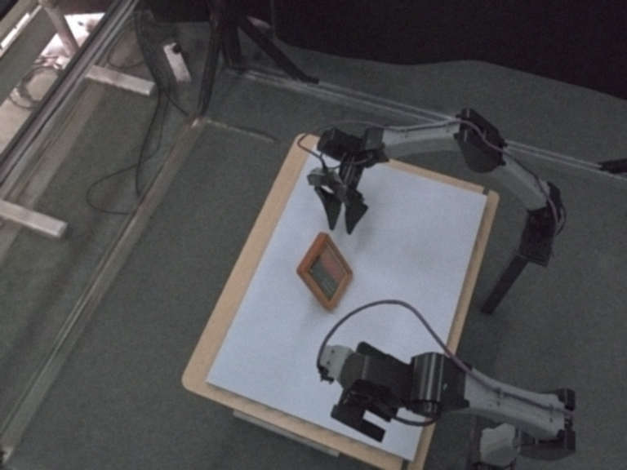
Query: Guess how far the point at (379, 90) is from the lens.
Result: ~8.5ft
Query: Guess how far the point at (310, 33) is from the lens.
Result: ~8.5ft
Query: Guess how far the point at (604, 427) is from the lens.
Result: ~6.3ft
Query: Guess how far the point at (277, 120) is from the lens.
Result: ~8.2ft
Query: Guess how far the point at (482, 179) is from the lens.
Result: ~7.7ft
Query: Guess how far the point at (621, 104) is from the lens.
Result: ~8.3ft
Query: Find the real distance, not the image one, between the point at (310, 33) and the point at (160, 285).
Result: ~4.1ft
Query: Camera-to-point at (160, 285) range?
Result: ~7.1ft
